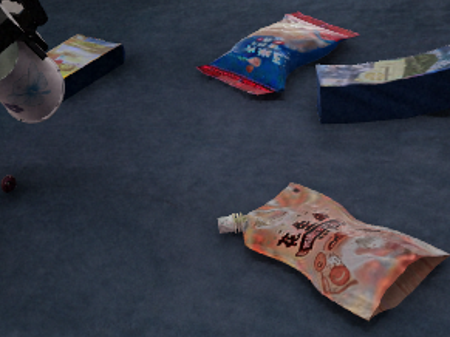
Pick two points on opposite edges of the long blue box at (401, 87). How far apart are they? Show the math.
Actual size ≈ 6.9 cm
Endpoints: (397, 58), (407, 118)
Size in pixels = sqrt((407 - 397)^2 + (118 - 58)^2) = 61 px
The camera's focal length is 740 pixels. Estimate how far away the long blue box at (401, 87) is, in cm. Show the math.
Depth = focal length * actual size / size in pixels = 740 * 6.9 / 61 = 83.7 cm
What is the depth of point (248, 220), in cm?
70.3
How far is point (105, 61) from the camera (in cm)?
101.4
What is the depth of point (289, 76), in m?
0.951
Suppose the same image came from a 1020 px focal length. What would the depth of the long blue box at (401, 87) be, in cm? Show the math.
Depth = focal length * actual size / size in pixels = 1020 * 6.9 / 61 = 115.4 cm
